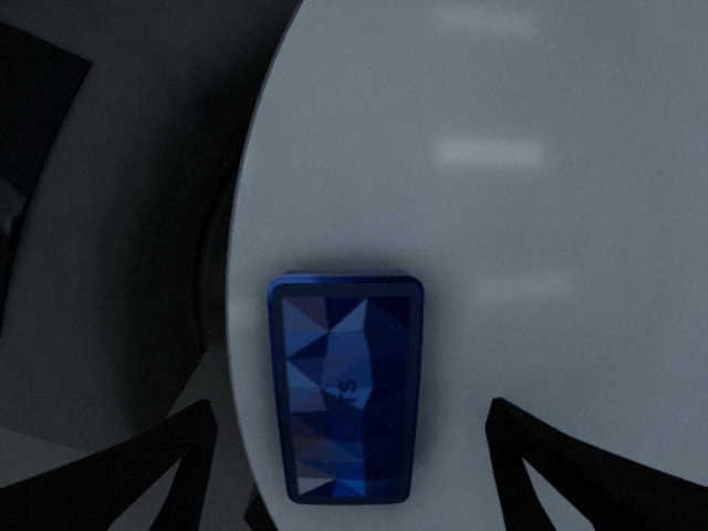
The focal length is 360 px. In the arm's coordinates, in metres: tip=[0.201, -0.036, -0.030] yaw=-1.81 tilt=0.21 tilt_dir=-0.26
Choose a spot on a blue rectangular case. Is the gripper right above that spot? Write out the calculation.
Blue rectangular case: pixel (366, 399)
Where the gripper would land: (350, 408)
Error right in the image ≈ 0.005 m
Error up in the image ≈ 0.003 m
Image right, in the arm's axes = (cos(yaw), sin(yaw)) = (cos(-1.81), sin(-1.81)) = (-0.237, -0.972)
Image up, in the arm's axes = (-sin(yaw), cos(yaw)) = (0.972, -0.237)
Move = error right × image right + error up × image up = 0.005 × (-0.237, -0.972) + 0.003 × (0.972, -0.237) = (0.002, -0.006) m
New position = tip + move = (0.201, -0.036) + (0.002, -0.006) = (0.203, -0.042) m
Distance to move = √(0.002² + (-0.006)²) = 0.006 m
Lined up (within 0.02 m)? 0.006 < 0.02, so yes
